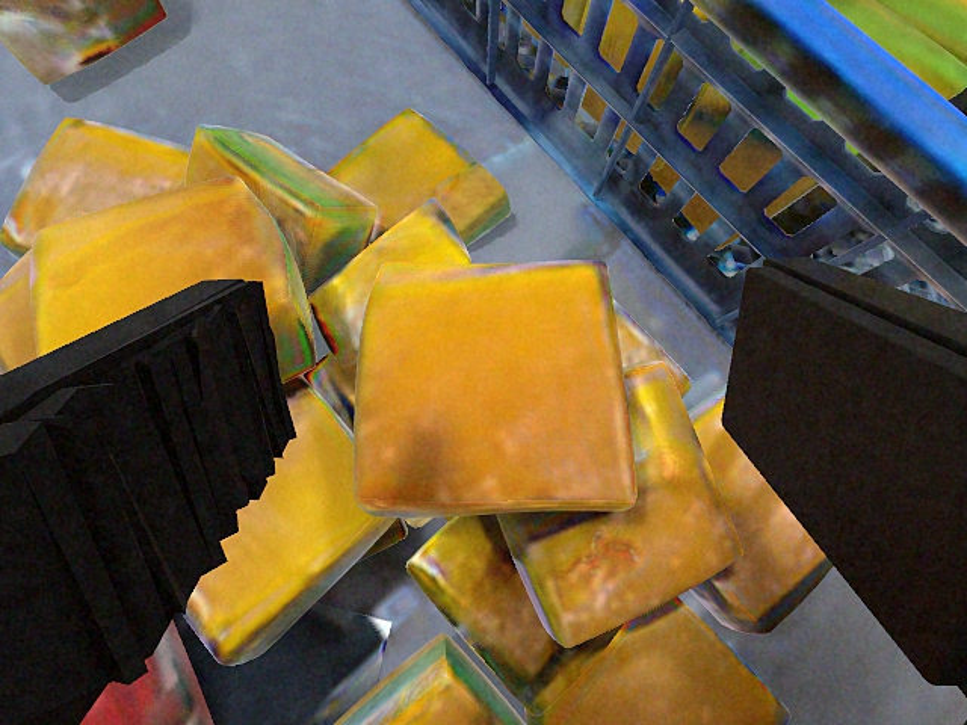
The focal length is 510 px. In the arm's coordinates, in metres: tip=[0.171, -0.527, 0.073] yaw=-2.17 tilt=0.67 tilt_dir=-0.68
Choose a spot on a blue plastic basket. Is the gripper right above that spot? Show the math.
Blue plastic basket: at (910, 151)
Going straight down, the gripper lands at: (489, 415)
Gap right in the picture ≈ 0.108 m
Gap up in the picture ≈ 0.060 m
Picture right, in the arm's axes = (cos(yaw), sin(yaw)) = (cos(-2.17), sin(-2.17)) = (-0.564, -0.826)
Picture up, in the arm's axes = (-sin(yaw), cos(yaw)) = (0.826, -0.564)
Move = gap right × picture right + gap up × picture up = 0.108 × (-0.564, -0.826) + 0.060 × (0.826, -0.564) = (-0.011, -0.123) m
New position = tip + move = (0.171, -0.527) + (-0.011, -0.123) = (0.160, -0.650) m
Length of the move = √((-0.011)² + (-0.123)²) = 0.123 m
Lined up (within 0.02 m)? 0.123 ≥ 0.02, so no
